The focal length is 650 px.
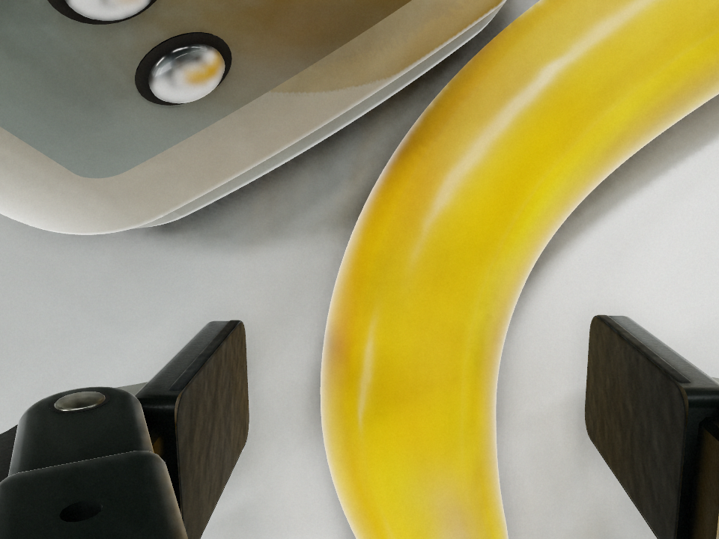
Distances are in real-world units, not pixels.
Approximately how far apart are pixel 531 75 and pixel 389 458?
71 mm

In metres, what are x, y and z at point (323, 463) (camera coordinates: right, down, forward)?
(-0.008, 0.041, 0.141)

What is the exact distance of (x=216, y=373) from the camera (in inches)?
3.74

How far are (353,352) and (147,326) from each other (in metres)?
0.065

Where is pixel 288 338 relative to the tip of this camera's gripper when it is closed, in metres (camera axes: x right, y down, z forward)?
(-0.026, -0.002, 0.029)

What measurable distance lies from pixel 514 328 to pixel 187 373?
0.078 metres

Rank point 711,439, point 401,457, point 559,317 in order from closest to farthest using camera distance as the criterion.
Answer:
point 711,439 → point 401,457 → point 559,317

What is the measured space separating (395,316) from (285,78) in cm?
4.4

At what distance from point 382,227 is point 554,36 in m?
0.046

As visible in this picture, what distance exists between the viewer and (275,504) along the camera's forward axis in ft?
0.461

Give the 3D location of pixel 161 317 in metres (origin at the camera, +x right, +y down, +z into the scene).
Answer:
(-0.046, 0.011, 0.155)

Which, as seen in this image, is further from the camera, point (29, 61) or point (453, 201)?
point (453, 201)

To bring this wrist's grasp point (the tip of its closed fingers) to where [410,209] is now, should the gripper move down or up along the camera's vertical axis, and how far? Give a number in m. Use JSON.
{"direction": "up", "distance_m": 0.028}

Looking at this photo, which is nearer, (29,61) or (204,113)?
(29,61)

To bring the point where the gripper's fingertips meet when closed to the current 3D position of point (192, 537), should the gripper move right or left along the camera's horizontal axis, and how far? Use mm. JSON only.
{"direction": "left", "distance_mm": 31}

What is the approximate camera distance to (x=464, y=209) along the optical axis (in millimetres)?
112

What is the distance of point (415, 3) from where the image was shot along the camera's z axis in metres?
0.113

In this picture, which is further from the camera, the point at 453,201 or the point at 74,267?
the point at 74,267

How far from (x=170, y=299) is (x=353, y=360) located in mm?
62

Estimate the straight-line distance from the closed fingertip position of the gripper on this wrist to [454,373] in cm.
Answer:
1.2

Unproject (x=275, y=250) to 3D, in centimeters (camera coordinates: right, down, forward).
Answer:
(-1.9, -0.4, 15.4)

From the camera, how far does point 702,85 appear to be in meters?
0.121

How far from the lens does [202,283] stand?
0.155m

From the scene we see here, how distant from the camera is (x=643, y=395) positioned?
88 millimetres

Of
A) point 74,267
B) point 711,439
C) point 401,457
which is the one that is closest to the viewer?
point 711,439

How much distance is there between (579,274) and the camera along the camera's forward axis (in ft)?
0.462

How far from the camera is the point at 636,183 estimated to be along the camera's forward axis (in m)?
0.143
